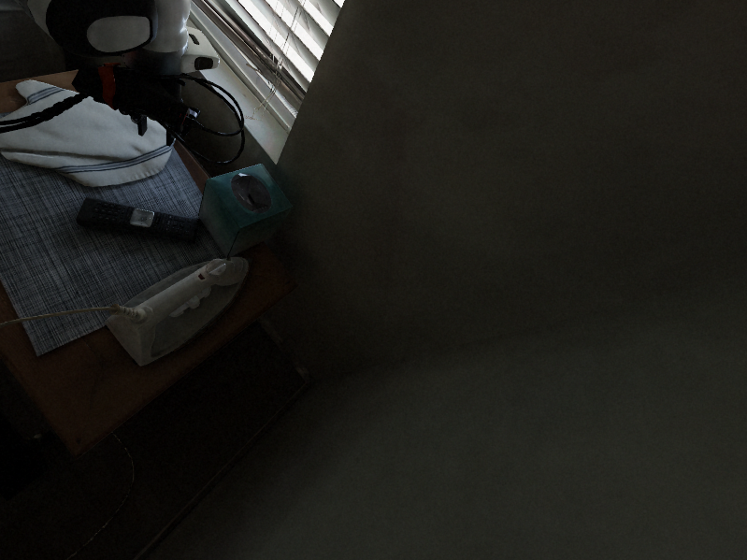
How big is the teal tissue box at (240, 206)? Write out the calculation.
Real span ≈ 16.7 cm
Endpoints: (207, 229), (276, 183)
Span in pixels = √((276 - 207)² + (229 - 183)²) = 83 px
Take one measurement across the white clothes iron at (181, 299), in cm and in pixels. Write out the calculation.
Real span ≈ 11.6 cm
Endpoints: (169, 275), (200, 335)
Span in pixels = √((200 - 169)² + (335 - 275)²) = 68 px
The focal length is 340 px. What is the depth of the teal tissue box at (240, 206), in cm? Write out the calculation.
Distance = focal length · real span / span in pixels = 340 · 16.7 / 83 = 68.4 cm
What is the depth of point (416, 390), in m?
0.568
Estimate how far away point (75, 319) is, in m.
0.537
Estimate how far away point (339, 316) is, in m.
0.843
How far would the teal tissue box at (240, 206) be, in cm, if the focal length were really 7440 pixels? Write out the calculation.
Distance = focal length · real span / span in pixels = 7440 · 16.7 / 83 = 1497.0 cm
